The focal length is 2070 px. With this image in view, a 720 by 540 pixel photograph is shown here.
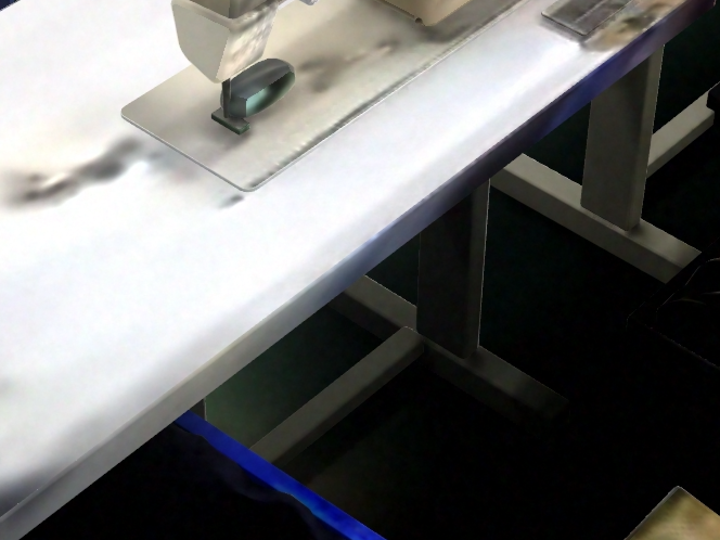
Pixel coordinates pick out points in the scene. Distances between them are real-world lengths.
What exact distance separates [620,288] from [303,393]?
500 mm

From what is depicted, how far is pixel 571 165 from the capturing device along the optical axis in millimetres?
3184

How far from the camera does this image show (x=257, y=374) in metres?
2.847

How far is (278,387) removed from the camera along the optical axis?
283.0cm

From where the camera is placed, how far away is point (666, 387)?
2446 mm

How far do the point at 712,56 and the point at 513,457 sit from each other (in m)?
0.962

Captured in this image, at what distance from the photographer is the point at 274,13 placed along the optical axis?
1.958 meters

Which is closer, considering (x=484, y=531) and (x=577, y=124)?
(x=484, y=531)

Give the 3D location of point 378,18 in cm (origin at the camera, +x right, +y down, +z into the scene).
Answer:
(2.0, -26.6, 219.6)

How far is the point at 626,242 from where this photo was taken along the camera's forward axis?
299.7 centimetres

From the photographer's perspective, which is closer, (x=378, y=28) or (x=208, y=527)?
(x=208, y=527)

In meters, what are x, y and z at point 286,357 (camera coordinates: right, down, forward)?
(-0.101, 0.121, 2.873)

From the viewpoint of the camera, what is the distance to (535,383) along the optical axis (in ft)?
9.090

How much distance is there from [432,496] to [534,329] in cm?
34.6

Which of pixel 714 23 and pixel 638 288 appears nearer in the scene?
pixel 638 288

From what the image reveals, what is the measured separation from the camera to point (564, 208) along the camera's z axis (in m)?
3.053

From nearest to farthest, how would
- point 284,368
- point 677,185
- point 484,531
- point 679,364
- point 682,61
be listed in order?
point 679,364 < point 484,531 < point 284,368 < point 677,185 < point 682,61

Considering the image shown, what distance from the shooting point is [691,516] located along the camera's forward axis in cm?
212.3

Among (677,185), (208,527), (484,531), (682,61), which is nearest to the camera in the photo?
(208,527)

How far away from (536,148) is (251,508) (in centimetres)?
129.1

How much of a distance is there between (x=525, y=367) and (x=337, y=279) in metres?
0.977

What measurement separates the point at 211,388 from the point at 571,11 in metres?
0.637

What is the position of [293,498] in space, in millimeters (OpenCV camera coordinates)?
(-66, 227, 2068)
